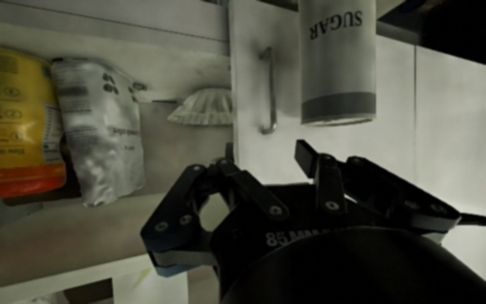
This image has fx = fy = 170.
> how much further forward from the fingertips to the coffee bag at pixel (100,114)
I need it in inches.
3.3 inches.
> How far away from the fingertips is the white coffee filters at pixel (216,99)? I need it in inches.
8.4 inches.
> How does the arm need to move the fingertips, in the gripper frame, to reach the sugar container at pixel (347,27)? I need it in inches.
3.1 inches right, then 4.3 inches up, then 1.2 inches forward.
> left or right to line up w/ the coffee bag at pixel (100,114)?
Left.
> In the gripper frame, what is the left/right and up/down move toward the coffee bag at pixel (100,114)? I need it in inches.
8.3 inches left, then 0.7 inches up.
